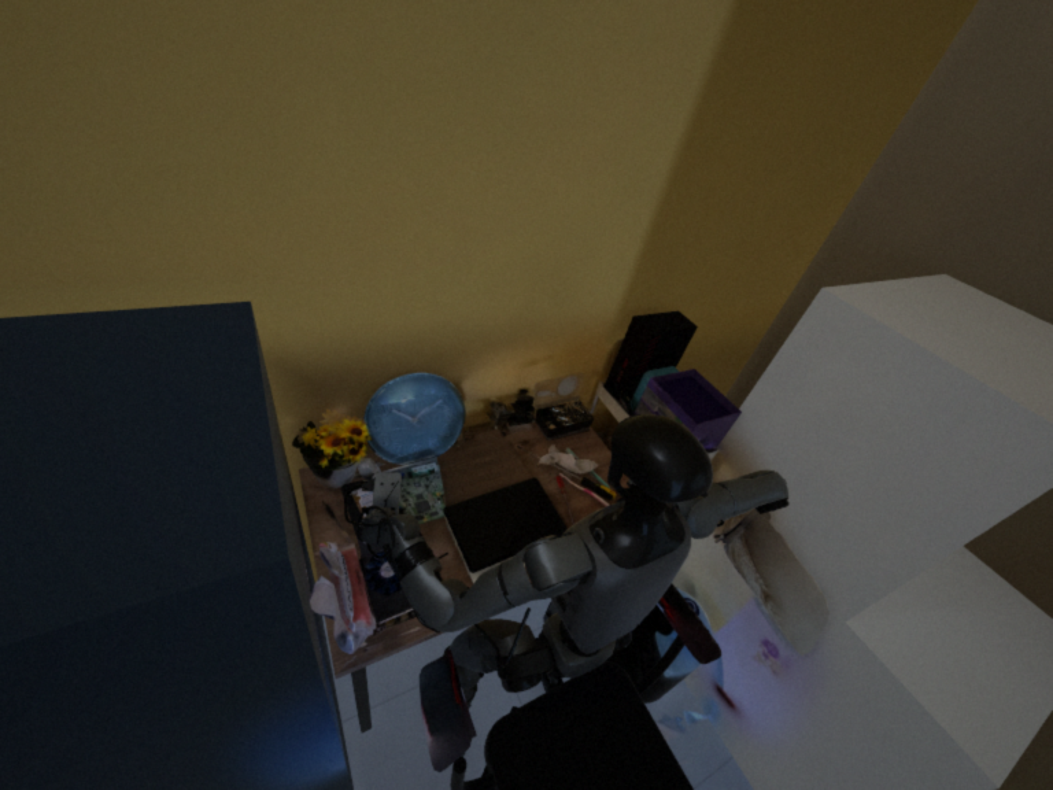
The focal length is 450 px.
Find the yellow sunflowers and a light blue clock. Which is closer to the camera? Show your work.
Yellow sunflowers: at (351, 434), depth ~ 99.7 cm
Light blue clock: at (428, 428), depth ~ 114.6 cm
Compare the depths: 99.7 < 114.6
Answer: yellow sunflowers
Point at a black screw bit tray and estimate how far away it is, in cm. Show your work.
Pixel: (561, 394)
Edges: (554, 378), (567, 435)
Apparent size = sqrt((567 - 554)**2 + (435 - 378)**2) = 58 px
Real size ~ 17.4 cm
Depth = focal length * real size / apparent size = 450 * 17.4 / 58 = 135.0 cm
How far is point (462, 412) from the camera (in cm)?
116.5
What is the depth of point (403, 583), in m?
0.716
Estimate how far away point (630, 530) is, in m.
0.669
